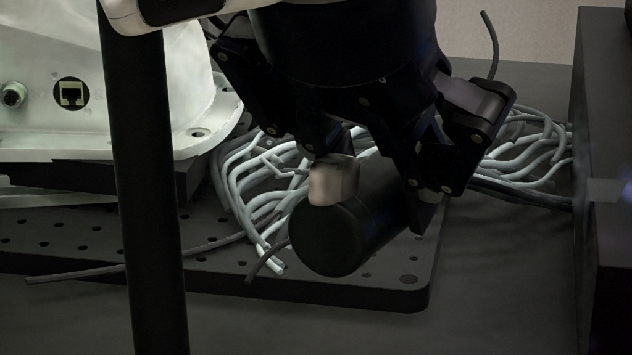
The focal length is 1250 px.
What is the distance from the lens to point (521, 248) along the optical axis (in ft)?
2.64

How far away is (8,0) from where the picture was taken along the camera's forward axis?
786 millimetres

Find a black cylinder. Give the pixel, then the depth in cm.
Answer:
(337, 240), 55.7 cm

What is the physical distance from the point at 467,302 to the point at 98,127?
0.26 meters

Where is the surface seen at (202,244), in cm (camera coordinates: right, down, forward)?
(-7.1, 4.2, 77.8)

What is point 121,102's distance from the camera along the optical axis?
544 mm

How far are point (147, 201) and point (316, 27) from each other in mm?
145

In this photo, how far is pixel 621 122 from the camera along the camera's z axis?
2.481ft

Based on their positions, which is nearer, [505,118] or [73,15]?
[505,118]

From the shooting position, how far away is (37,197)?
0.82m

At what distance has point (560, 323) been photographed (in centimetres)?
72.6

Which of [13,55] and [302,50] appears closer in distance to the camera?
[302,50]

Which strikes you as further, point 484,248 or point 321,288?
point 484,248

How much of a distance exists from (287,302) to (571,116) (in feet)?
1.02

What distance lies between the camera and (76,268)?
2.513 ft

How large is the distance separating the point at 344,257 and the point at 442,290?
213mm

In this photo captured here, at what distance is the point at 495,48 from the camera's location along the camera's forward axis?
2.563 ft

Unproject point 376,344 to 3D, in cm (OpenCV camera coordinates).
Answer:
(3.4, 9.4, 70.7)
